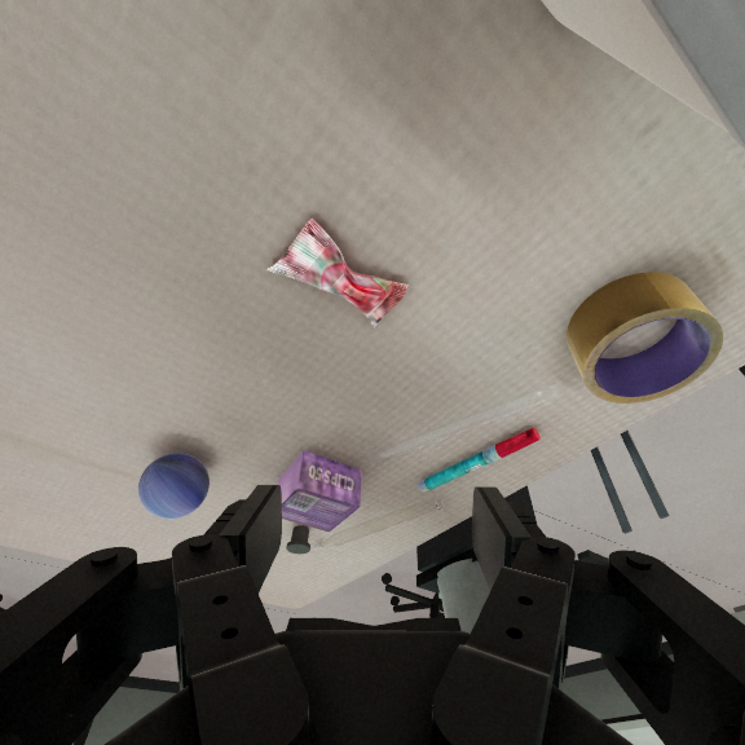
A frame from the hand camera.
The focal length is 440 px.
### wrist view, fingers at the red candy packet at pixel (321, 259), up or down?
up

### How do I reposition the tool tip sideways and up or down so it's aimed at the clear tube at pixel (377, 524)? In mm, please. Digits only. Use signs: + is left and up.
(6, -189)

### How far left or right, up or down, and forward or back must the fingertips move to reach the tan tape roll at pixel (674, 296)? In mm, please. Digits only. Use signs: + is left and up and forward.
(-193, 79, 148)

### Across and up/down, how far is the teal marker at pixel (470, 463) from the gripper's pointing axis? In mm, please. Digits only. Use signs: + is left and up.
(-92, -85)

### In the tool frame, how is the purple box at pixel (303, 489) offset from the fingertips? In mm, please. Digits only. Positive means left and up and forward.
(76, -100, 272)

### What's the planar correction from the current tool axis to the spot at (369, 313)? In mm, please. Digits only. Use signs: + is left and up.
(8, 68)

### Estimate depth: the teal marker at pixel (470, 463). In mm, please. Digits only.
458

